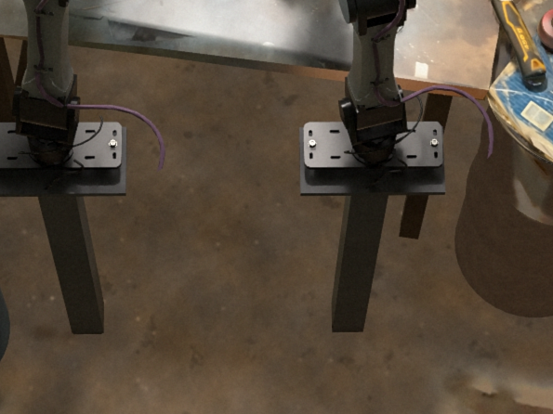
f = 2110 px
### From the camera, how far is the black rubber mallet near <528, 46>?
The camera is 3.11 m from the black rubber mallet near <528, 46>.

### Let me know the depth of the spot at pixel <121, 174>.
The spot at pixel <121, 174> sits about 3.05 m away.

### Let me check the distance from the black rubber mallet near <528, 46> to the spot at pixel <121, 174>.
Straight line: 0.63 m.

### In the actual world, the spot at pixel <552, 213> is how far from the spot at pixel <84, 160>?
About 0.77 m.

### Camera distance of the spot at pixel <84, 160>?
I'd say 3.03 m.

